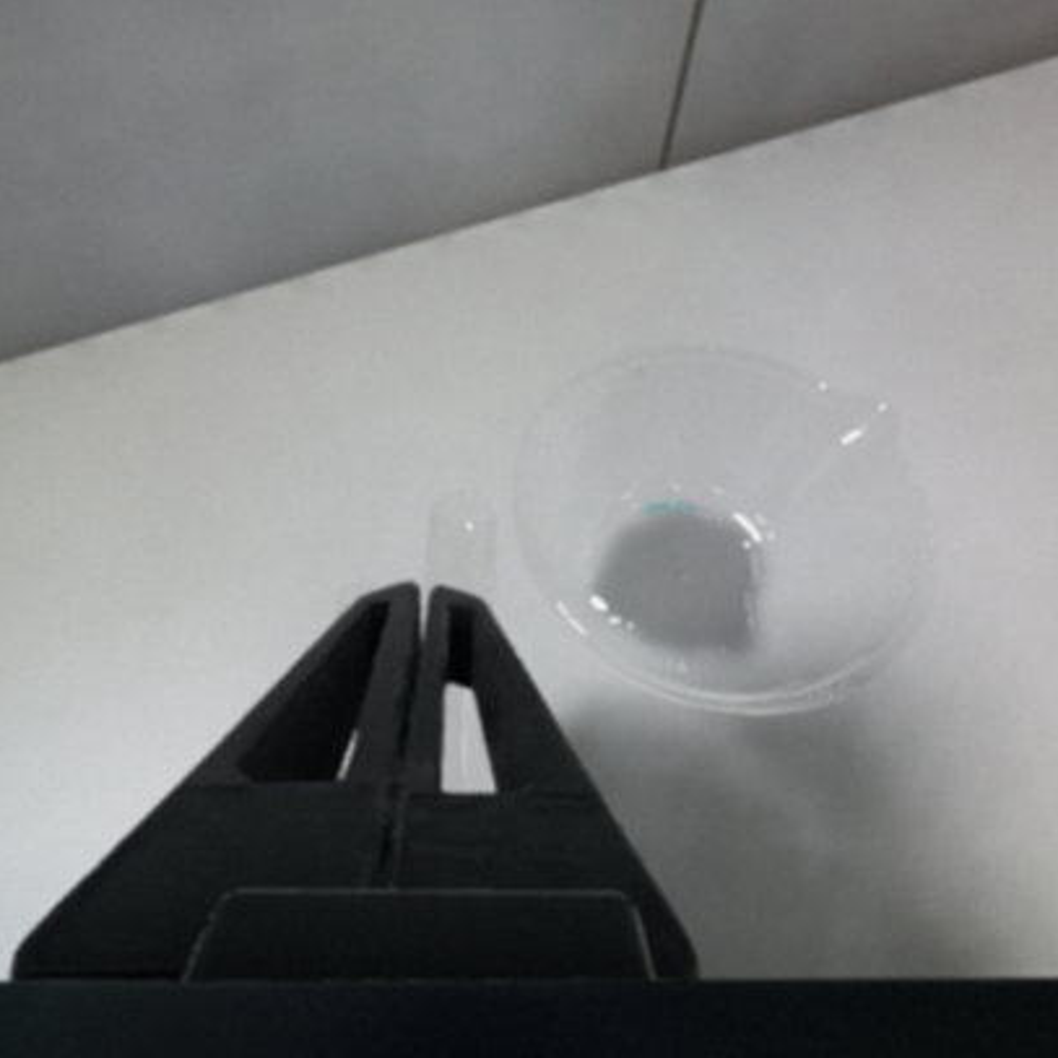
<question>What does the clear glass container measure across? [cm]</question>
<answer>Around 8.6 cm across.</answer>
<question>Checking: how far is the clear glass container from my camera right now? [cm]</question>
<answer>That's 19.1 cm.</answer>
